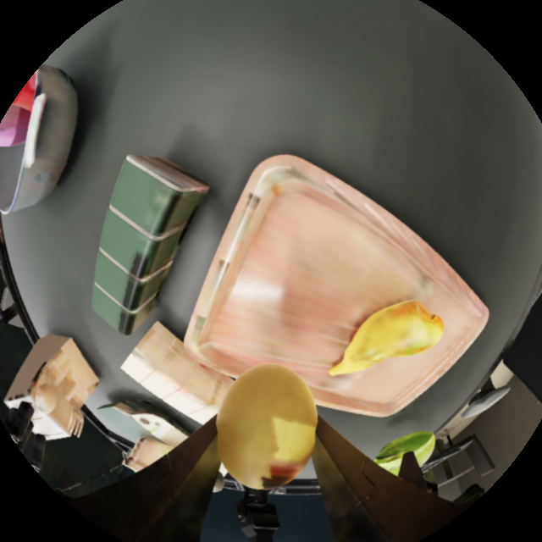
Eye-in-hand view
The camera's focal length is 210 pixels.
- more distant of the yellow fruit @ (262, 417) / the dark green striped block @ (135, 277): The dark green striped block
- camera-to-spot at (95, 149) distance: 95mm
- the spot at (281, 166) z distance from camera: 88mm
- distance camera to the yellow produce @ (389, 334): 98mm
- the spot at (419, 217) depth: 100mm
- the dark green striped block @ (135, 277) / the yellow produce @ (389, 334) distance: 133mm
